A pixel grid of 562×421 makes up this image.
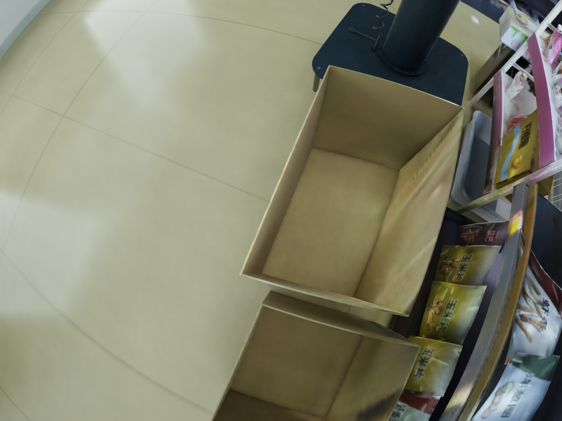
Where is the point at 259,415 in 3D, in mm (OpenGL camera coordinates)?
(-66, -634, -693)

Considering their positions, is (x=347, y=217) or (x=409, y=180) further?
(x=347, y=217)

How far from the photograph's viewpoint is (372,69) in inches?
31.71

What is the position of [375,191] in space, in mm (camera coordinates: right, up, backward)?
(344, 68, -967)

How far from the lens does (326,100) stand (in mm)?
706

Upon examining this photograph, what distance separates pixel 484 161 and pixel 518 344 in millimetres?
925

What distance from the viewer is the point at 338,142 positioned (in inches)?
36.03

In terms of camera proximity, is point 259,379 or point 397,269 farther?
point 259,379

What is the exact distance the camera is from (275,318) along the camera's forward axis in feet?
2.86

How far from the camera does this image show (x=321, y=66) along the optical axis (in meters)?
0.81

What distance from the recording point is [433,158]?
26.12 inches

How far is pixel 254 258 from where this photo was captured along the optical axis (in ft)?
1.88

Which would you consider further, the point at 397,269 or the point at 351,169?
the point at 351,169

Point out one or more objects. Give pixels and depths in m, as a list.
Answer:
- open carton [366,214]: 0.948 m

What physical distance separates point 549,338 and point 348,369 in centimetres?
66.1

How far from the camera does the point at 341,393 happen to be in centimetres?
77.1

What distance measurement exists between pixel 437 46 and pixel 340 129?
1.932 feet

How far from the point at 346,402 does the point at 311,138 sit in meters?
0.82
